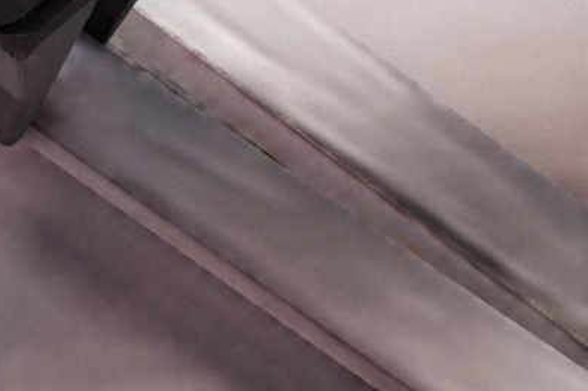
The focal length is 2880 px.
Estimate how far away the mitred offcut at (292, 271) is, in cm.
53.2
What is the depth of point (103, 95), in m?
0.54
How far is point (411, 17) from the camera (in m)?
0.59
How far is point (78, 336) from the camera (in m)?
0.54
